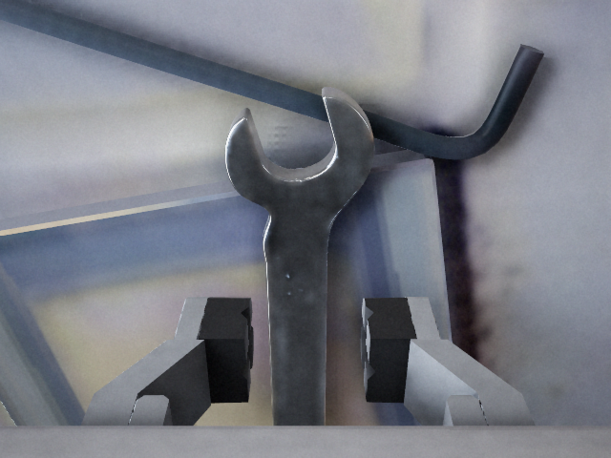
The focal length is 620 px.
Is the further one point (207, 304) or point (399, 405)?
point (399, 405)

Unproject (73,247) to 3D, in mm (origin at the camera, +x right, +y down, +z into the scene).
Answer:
(-61, 5, 163)

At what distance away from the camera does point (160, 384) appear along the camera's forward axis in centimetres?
11.5

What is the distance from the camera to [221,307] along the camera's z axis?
13.5 centimetres

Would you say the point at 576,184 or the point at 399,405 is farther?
the point at 399,405

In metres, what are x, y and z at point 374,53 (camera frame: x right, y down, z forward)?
(0.016, -0.041, 0.145)

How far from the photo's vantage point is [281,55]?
14.5cm

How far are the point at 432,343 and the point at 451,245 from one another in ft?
0.176

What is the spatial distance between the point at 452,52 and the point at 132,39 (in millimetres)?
74

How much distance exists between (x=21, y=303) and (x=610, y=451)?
14.9cm

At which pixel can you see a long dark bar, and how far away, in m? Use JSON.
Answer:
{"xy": [163, 55], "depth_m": 0.138}

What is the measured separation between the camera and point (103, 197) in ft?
0.539

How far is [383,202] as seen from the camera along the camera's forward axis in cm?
15.6

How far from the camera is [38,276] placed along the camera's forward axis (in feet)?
0.549

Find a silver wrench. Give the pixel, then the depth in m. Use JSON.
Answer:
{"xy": [301, 257], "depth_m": 0.156}

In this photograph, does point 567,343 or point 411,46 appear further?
point 567,343

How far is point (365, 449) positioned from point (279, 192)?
0.233ft

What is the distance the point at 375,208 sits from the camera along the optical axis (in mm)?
157

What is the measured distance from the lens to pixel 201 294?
17.0cm
